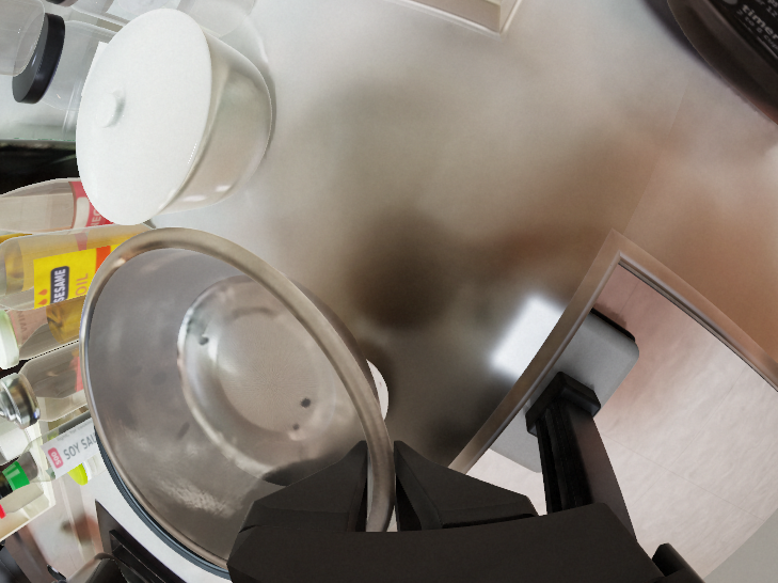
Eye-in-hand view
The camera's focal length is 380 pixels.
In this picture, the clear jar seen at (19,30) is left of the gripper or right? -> Left.
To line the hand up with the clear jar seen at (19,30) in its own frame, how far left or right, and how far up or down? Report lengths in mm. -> Left by 313 millimetres, then up by 276 millimetres.
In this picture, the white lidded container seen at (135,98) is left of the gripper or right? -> Left.
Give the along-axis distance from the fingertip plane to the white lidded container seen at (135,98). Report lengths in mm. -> About 104 millimetres.
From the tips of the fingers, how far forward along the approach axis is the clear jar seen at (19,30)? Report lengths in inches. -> About 3.3 inches.
